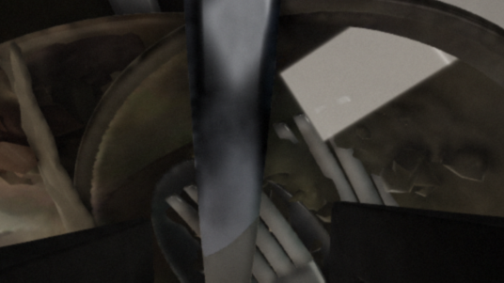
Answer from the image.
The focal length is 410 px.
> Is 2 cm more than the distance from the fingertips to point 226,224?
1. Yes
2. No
1
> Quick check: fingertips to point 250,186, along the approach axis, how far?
0.5 cm
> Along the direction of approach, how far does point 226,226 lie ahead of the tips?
0.6 cm
